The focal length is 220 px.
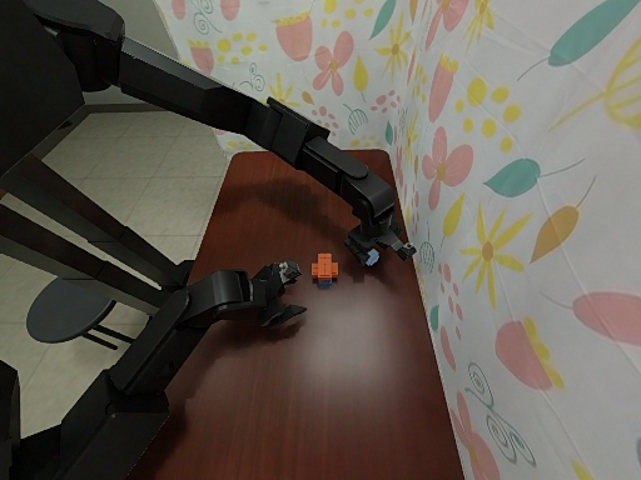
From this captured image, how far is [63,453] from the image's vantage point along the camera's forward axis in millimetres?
281

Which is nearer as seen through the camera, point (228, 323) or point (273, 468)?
point (273, 468)

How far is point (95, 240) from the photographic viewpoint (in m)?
0.525

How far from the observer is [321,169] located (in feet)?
1.556

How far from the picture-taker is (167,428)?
429 mm

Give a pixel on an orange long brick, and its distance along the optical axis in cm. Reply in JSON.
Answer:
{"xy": [323, 275], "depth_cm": 52.1}

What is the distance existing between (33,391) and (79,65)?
1640 mm

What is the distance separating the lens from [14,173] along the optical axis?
35.7 cm

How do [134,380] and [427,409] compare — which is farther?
[427,409]

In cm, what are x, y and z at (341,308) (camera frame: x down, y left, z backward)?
(16.4, -5.0, -54.0)

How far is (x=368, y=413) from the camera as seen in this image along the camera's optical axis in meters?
0.431

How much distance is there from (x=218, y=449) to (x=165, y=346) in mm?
239

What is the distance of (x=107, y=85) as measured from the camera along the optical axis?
39.8cm

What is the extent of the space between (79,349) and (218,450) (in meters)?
1.374

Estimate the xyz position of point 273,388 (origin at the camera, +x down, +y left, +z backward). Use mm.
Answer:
(302, 96, -458)

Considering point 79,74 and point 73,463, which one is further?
point 79,74

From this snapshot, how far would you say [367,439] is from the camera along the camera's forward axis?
41.0 cm

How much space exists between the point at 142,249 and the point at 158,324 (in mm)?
348
